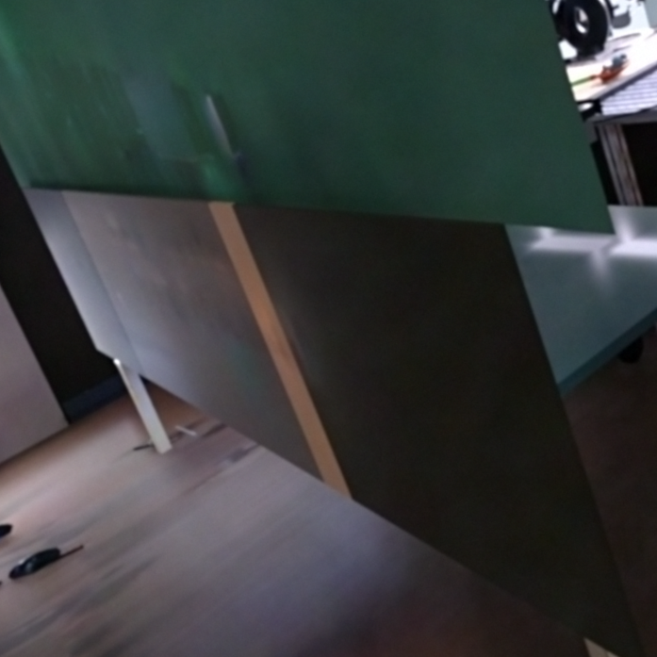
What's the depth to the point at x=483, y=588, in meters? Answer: ~2.14 meters
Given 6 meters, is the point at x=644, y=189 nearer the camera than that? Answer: yes
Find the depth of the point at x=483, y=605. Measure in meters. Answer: ~2.09 meters
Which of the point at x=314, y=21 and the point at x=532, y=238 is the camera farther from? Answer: the point at x=532, y=238
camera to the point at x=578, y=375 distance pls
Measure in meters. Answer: ~1.27 meters
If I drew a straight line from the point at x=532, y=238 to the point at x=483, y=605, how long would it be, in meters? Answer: ~0.82 meters
